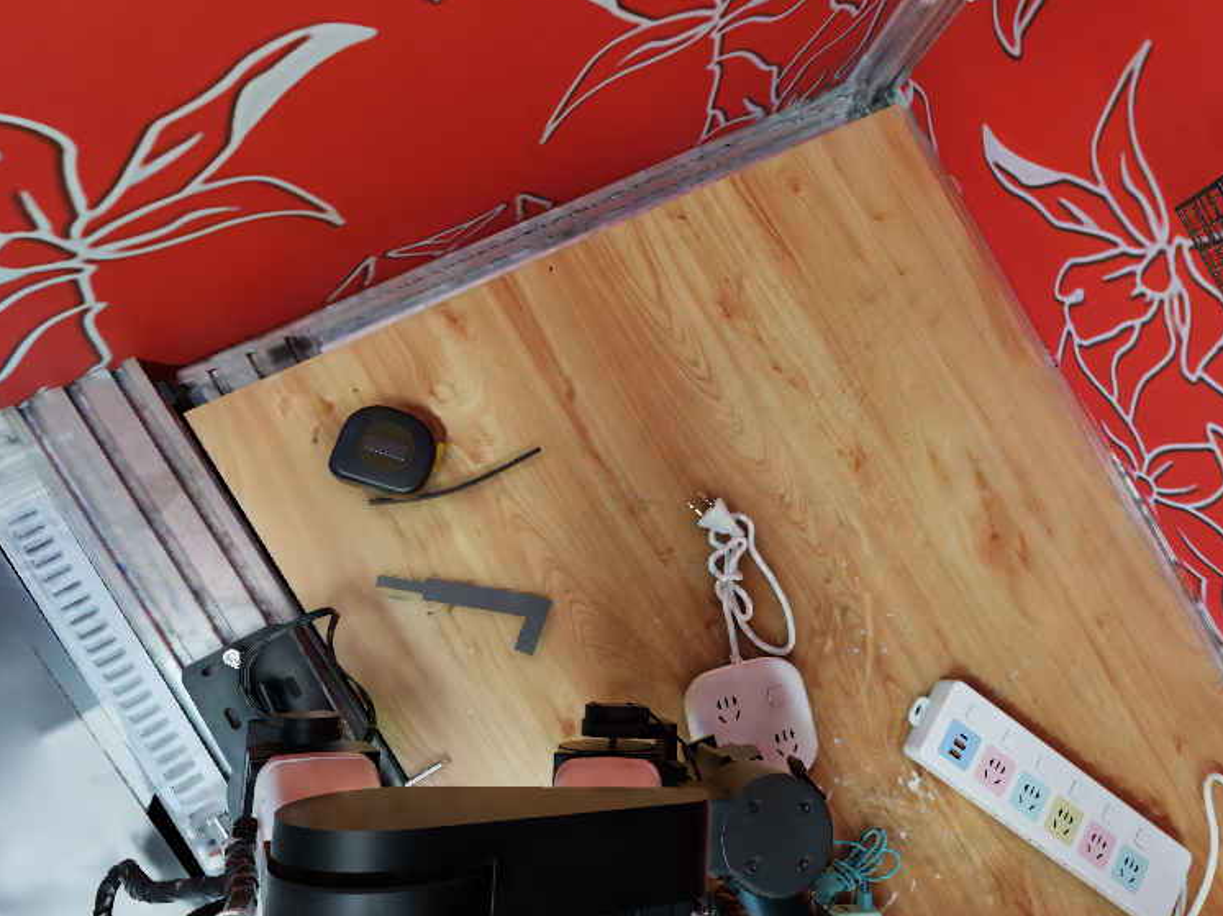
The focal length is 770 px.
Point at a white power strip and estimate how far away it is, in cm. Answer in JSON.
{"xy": [1030, 780], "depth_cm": 68.3}
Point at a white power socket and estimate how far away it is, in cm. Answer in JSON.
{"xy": [735, 695], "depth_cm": 61.2}
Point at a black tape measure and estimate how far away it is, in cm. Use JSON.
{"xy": [369, 456], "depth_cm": 55.4}
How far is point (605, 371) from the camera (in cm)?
65.0
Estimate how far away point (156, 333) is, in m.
0.539
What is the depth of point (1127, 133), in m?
0.646
